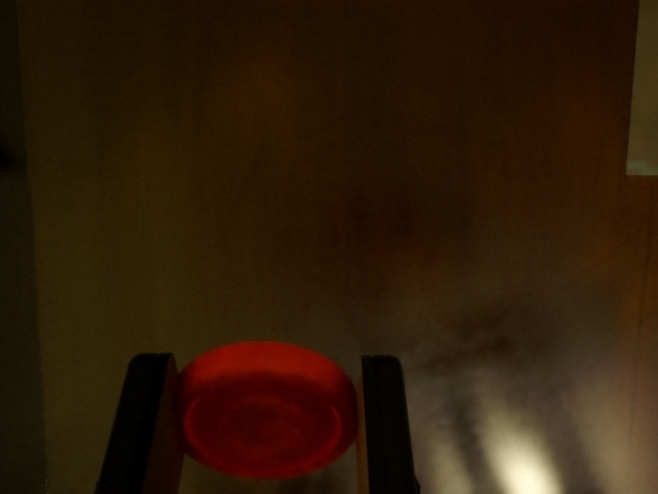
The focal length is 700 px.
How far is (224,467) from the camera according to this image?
12.0 cm

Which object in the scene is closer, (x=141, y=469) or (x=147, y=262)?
(x=141, y=469)

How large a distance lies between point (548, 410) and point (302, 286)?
0.12 m

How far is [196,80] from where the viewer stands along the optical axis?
307 mm

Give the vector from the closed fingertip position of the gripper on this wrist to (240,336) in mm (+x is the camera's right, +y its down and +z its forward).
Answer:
(-30, 18, 207)

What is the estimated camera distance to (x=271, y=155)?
30.9 centimetres

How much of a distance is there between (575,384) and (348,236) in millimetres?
120

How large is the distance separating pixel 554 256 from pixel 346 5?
0.457ft

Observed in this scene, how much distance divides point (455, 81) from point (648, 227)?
0.337 feet

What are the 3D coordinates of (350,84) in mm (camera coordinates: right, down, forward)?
(9, -70, 302)

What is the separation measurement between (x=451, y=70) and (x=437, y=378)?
0.443 feet

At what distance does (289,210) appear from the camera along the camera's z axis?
31.2 cm

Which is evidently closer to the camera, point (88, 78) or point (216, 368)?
point (216, 368)

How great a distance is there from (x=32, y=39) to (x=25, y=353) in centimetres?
14.5

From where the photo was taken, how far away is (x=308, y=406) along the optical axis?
111mm

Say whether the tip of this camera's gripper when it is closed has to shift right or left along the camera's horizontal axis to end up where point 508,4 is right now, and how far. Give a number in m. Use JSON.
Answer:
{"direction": "right", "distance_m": 0.085}

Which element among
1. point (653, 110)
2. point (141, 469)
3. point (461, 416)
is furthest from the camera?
point (461, 416)

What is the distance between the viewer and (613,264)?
30.4cm

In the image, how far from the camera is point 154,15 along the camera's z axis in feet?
1.00

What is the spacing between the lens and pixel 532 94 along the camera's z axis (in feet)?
0.97

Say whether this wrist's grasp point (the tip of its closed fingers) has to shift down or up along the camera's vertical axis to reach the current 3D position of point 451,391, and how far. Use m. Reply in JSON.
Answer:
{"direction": "down", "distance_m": 0.042}

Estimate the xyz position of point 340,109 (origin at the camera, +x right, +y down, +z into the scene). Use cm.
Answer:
(0.5, -5.9, 30.4)

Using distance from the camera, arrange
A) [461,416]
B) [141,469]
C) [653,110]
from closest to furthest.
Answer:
[141,469]
[653,110]
[461,416]

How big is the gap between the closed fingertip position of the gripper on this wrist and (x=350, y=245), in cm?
19.9

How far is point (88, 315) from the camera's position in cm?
32.6

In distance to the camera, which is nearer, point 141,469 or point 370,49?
point 141,469

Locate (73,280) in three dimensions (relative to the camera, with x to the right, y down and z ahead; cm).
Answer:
(-11.9, 1.6, 32.4)
